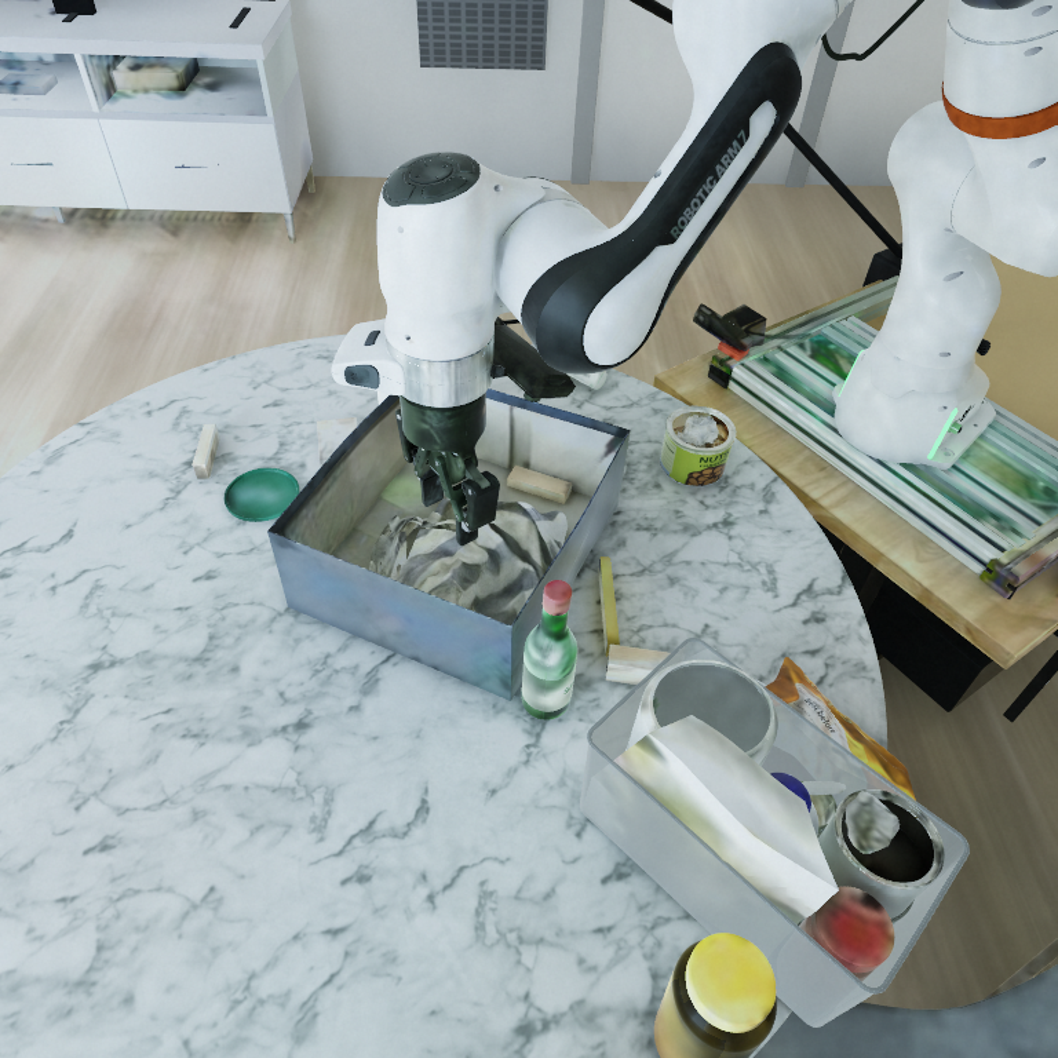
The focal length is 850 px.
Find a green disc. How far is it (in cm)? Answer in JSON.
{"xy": [276, 493], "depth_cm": 102.8}
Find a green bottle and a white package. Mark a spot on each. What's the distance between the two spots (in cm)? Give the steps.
Green bottle: pixel (548, 700), depth ≈ 80.1 cm
White package: pixel (773, 827), depth ≈ 54.2 cm
Offset in the image plane ≈ 14.0 cm
Depth offset = 80.1 - 54.2 = 25.9 cm
Distance = sqrt(offset in the image plane^2 + depth offset^2) = sqrt(14.0^2 + 25.9^2) = 29.4 cm
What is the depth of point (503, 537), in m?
0.90
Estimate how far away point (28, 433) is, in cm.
219.3
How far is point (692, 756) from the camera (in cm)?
58.9
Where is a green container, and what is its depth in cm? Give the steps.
Location: (675, 455)
Opposite edges: (690, 486), (704, 406)
Apparent size = sqrt((704 - 690)^2 + (486 - 406)^2) = 81 px
True size ≈ 10.3 cm
Distance = focal length * true size / apparent size = 850 * 10.3 / 81 = 108.1 cm
